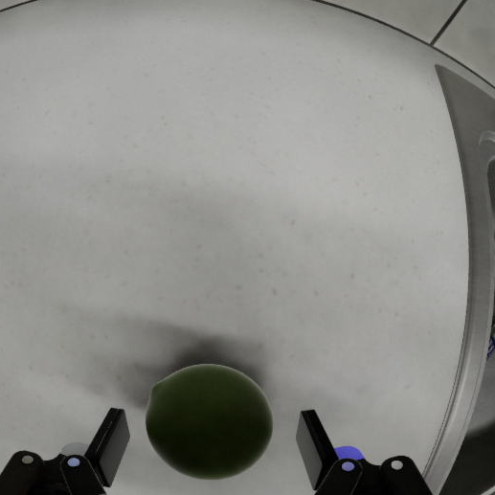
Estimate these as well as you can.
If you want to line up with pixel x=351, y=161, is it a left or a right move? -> Right.
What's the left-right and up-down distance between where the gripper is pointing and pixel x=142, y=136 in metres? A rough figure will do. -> Left: 0.05 metres; up: 0.16 metres.
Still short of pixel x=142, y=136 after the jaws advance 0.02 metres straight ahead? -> Yes.
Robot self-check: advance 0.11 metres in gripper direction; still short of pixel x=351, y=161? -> No.
